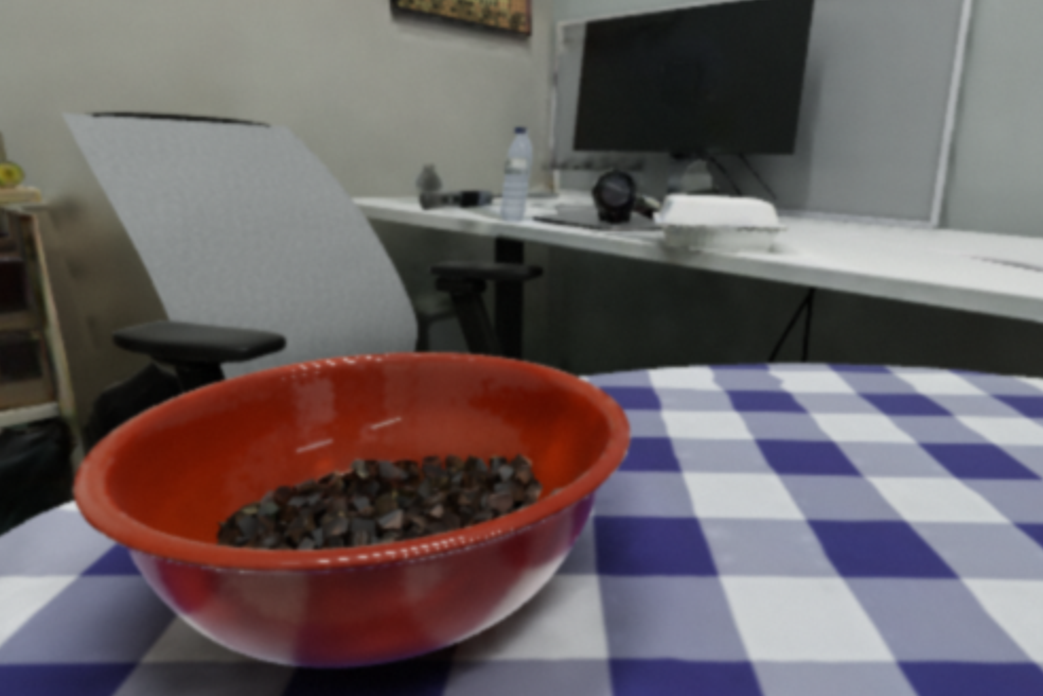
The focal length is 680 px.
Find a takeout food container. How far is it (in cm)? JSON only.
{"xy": [753, 228], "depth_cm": 103.4}
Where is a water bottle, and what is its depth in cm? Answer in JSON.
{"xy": [520, 177], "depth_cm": 131.6}
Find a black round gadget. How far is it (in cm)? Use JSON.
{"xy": [613, 189], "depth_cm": 126.5}
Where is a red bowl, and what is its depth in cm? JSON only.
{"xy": [558, 421], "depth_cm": 27.6}
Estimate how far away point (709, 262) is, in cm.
102.8
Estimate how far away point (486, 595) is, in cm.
17.9
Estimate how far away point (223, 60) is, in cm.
151.6
